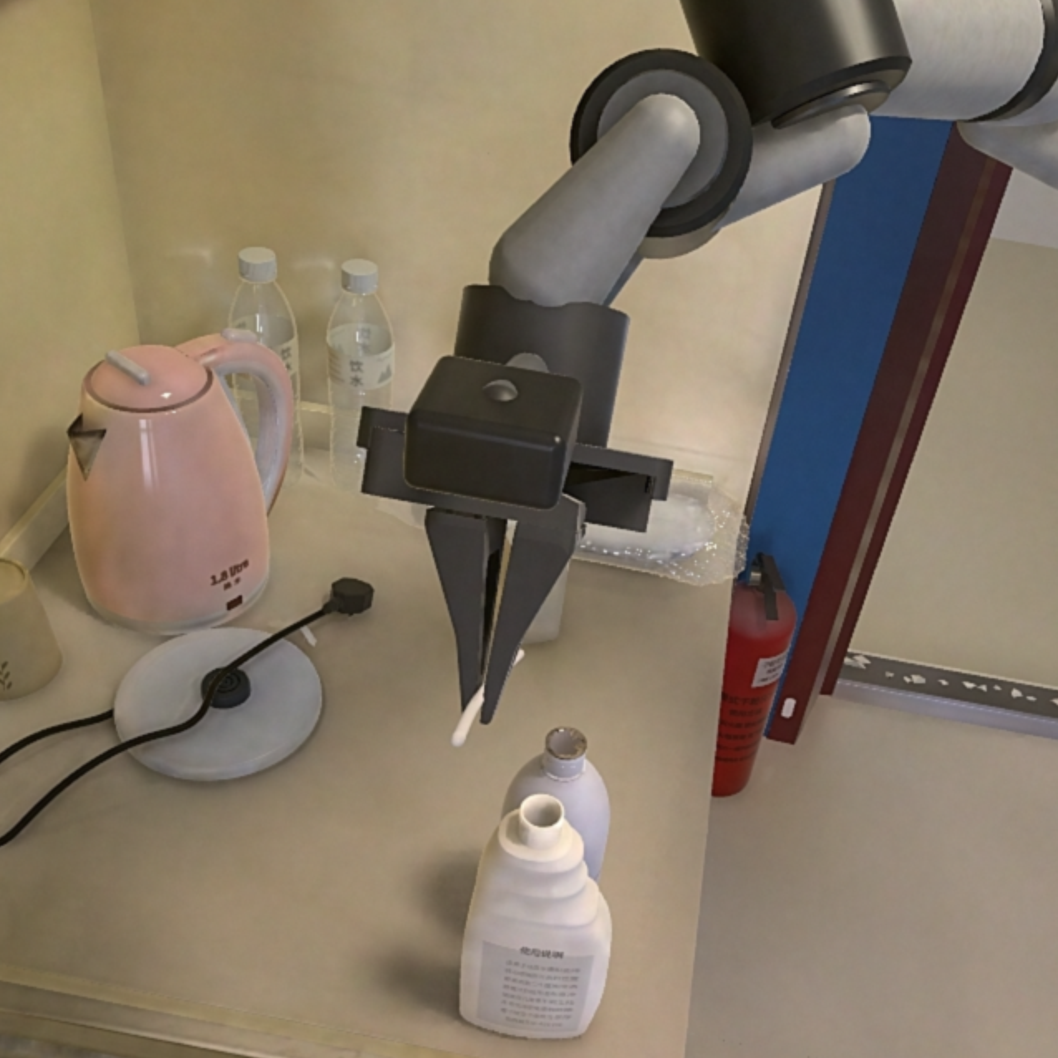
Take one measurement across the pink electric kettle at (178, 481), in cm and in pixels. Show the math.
Real size ≈ 19.5 cm
Edge pixels: (66, 481), (283, 481)
Apparent size = 283 - 66 = 217 px
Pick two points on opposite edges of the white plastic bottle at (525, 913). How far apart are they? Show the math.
Real size ≈ 8.7 cm
Edge pixels: (469, 906), (611, 926)
Apparent size = √((611 - 469)² + (926 - 906)²) = 143 px
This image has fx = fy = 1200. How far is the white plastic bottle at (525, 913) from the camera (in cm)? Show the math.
Depth = focal length × real size / apparent size = 1200 × 8.7 / 143 = 73.0 cm
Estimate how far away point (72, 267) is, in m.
1.05
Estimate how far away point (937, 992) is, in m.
1.77
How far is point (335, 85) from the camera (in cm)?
101.1
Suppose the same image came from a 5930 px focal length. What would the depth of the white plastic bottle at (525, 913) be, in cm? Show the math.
Depth = focal length × real size / apparent size = 5930 × 8.7 / 143 = 360.8 cm
